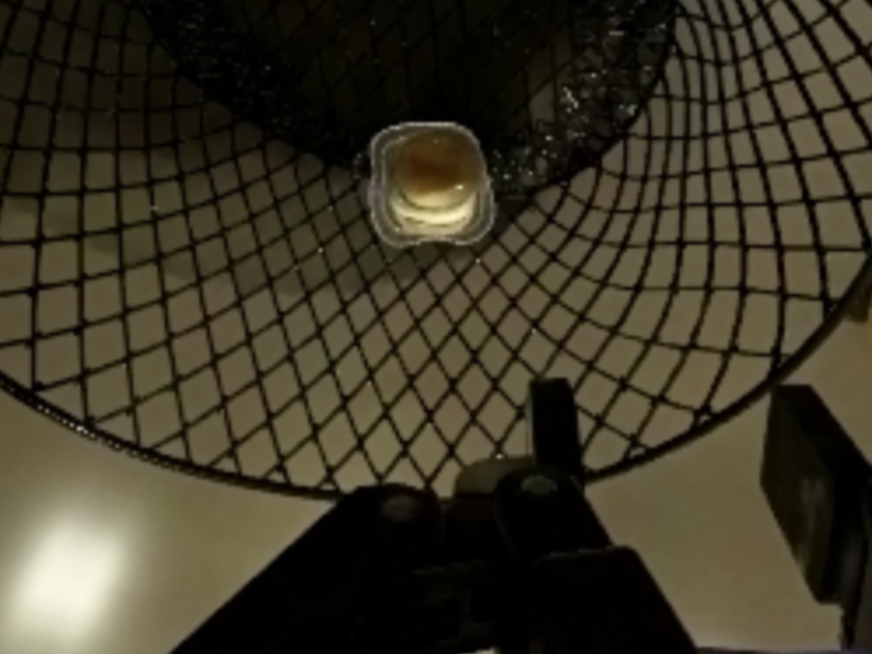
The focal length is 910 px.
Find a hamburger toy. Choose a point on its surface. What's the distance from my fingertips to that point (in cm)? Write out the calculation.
Where the fingertips would meet: pixel (664, 430), depth ≈ 17.0 cm
Hamburger toy: pixel (407, 183), depth ≈ 25.0 cm
Forward = object depth - fingertip depth = 25.0 - 17.0 = 8.0 cm
Right of the fingertips ≈ -5.7 cm
Down from the fingertips ≈ -6.0 cm
Total distance = sqrt(forward^2 + right^2 + down^2) = sqrt(8.0^2 + (-5.7)^2 + (-6.0)^2) = 11.5 cm
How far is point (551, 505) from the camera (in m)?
0.117
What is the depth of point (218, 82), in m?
0.257
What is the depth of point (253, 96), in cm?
26.5
